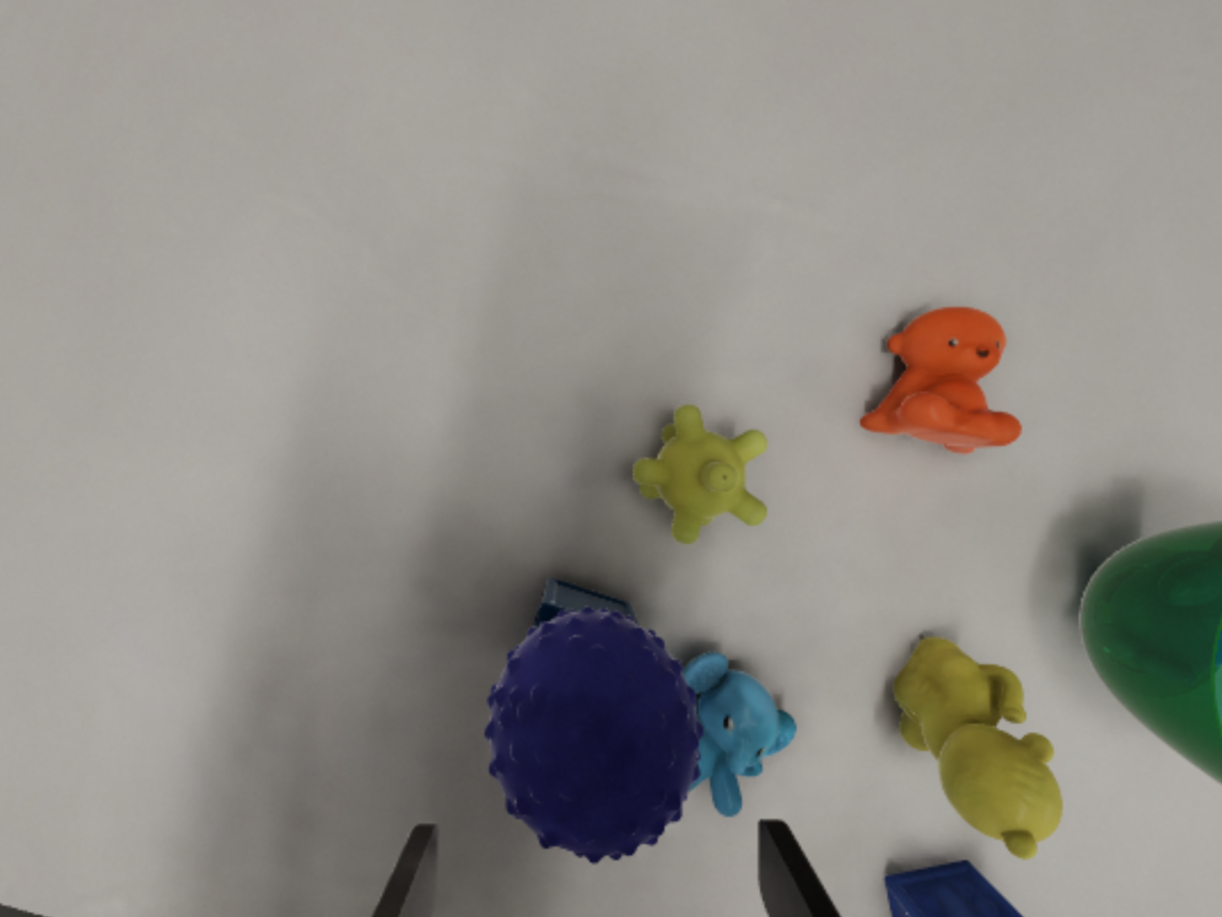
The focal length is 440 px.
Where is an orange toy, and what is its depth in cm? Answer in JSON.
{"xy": [931, 401], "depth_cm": 23.1}
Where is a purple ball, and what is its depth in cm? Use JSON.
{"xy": [599, 681], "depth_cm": 15.2}
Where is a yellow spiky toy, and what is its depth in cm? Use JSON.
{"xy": [686, 472], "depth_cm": 22.4}
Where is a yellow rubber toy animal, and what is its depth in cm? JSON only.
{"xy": [1022, 815], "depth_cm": 19.2}
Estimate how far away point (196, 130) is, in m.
0.282
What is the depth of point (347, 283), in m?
0.279
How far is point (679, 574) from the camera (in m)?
0.273
